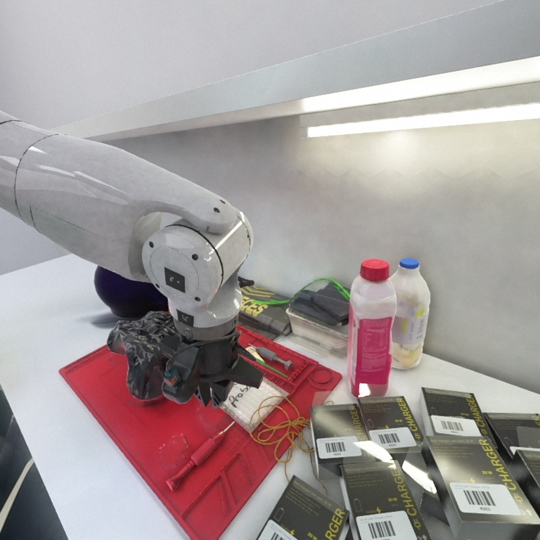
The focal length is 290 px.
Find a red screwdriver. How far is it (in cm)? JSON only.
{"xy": [171, 481], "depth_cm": 38.7}
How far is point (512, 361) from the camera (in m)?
0.490
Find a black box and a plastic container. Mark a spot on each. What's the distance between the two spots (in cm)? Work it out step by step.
Black box: pixel (335, 428), depth ≈ 42.1 cm
Plastic container: pixel (313, 333), depth ≈ 62.8 cm
Difference across the image ≈ 9.1 cm
Depth difference = 62.8 - 42.1 = 20.7 cm
Straight-line distance = √(difference across the image² + depth difference²) = √(9.1² + 20.7²) = 22.6 cm
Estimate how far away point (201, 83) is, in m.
0.699
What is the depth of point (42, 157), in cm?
23.7
